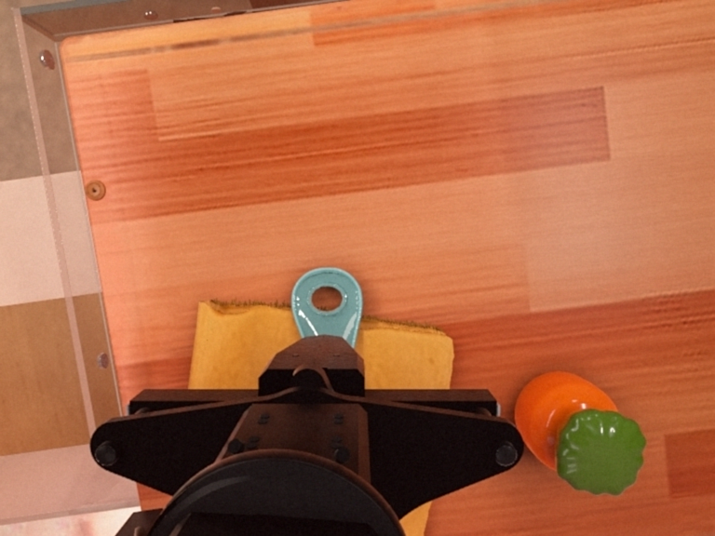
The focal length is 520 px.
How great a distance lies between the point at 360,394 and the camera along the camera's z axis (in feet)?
0.45

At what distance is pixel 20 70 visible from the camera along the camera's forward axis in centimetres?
67.5

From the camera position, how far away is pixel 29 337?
1.440ft

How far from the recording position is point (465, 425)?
0.12m

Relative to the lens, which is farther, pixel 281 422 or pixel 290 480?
pixel 281 422

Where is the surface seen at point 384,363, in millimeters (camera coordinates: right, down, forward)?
(11, 41, 223)

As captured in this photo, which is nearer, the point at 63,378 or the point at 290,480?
the point at 290,480

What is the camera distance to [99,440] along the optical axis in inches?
4.86

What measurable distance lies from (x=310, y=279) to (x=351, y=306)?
2.1cm

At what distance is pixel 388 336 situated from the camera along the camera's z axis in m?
0.22

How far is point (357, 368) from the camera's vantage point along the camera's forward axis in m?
0.14

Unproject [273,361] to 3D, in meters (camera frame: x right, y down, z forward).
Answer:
(-0.024, 0.026, 0.145)

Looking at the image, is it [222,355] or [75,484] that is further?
[75,484]

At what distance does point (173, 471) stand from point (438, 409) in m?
0.07

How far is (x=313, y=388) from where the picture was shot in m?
0.12

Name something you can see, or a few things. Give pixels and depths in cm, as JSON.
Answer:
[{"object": "toy vegetable", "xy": [545, 419], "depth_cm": 20.5}, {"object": "teal brush", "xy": [320, 324], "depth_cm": 22.2}]

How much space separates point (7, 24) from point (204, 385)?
2.279ft

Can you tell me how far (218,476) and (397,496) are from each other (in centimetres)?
6.5
